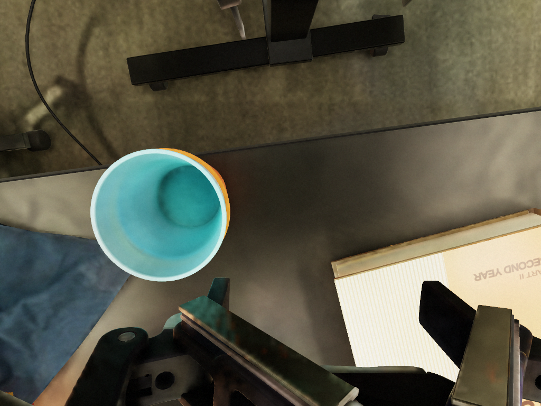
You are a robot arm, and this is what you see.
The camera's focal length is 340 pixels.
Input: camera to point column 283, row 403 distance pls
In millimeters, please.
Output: 73 mm
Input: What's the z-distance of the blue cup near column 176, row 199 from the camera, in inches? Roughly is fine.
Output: 11 in
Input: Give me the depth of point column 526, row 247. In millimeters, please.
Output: 264 mm
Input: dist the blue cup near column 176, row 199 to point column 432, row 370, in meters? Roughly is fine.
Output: 0.26 m
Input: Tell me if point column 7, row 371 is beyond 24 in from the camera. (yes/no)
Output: no
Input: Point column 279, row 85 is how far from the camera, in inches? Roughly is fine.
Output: 39 in
